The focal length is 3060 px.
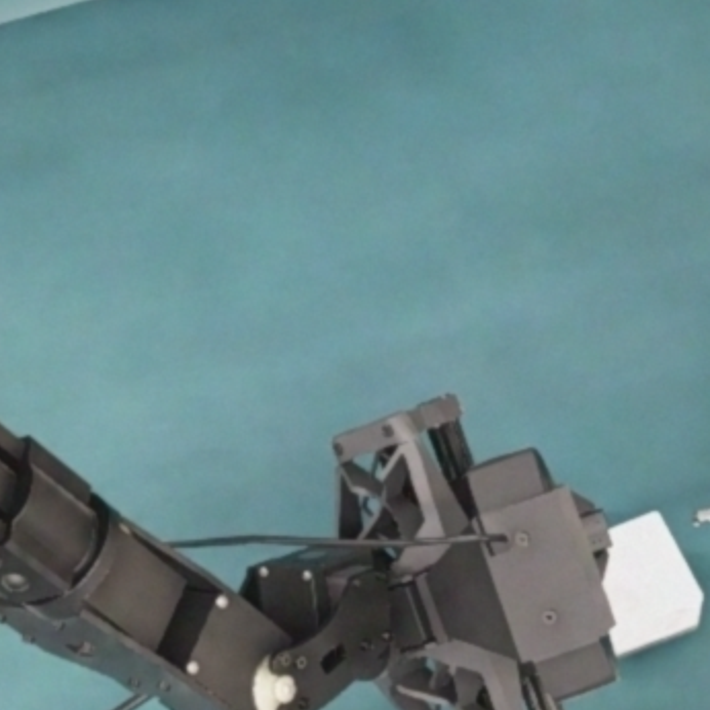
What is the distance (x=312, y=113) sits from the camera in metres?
1.509

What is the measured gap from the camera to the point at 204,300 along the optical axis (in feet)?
4.757

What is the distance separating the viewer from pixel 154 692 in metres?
1.104

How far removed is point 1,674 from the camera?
52.90 inches

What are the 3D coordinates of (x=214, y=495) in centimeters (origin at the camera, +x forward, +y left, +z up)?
(139.0, 6.4, -6.4)

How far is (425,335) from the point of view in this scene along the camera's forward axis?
143.4 cm

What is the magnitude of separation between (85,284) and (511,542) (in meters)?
0.415

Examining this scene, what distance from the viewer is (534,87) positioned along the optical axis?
151.2cm

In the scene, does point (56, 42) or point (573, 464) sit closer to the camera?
point (573, 464)

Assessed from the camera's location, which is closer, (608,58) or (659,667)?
(659,667)

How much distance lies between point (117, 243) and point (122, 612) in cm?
43.2

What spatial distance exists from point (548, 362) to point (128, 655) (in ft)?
1.322

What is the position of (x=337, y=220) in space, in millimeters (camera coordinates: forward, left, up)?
(1473, 8, 64)

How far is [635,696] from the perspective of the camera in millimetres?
1325

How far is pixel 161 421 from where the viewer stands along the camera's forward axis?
1.413m

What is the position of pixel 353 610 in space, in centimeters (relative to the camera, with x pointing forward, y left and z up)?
(113.2, 0.0, -9.5)

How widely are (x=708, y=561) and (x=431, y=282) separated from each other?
19.7 cm

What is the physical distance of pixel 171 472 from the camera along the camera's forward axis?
1398 mm

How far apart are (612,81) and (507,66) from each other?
0.052 metres

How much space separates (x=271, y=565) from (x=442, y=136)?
1.325ft

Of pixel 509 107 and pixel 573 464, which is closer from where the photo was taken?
pixel 573 464
